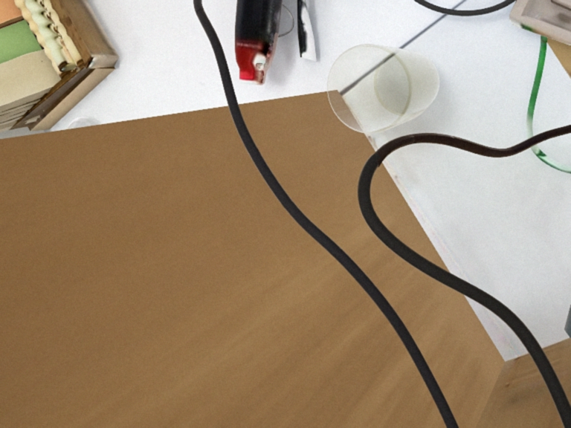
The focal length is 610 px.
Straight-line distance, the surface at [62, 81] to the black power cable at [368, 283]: 54.3 cm.
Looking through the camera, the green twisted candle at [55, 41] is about 71.5 cm away.
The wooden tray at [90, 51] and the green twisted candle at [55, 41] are 4.8 cm apart.
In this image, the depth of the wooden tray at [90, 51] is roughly 70.6 cm.
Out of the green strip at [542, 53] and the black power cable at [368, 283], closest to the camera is the black power cable.
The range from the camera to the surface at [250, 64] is 59.3 cm.
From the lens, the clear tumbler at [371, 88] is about 58.3 cm away.
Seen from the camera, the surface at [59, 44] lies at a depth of 71.7 cm.
